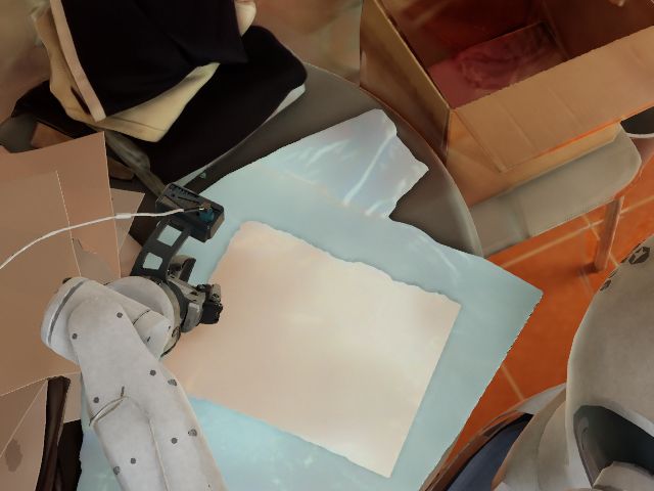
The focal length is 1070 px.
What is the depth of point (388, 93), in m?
1.564
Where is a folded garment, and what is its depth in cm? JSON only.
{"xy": [96, 107], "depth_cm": 124.0}
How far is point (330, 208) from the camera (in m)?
1.326
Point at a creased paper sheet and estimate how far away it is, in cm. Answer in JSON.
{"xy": [281, 361], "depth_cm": 124.0}
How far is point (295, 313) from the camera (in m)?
1.265
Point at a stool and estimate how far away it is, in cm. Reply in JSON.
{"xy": [598, 175], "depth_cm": 165.4}
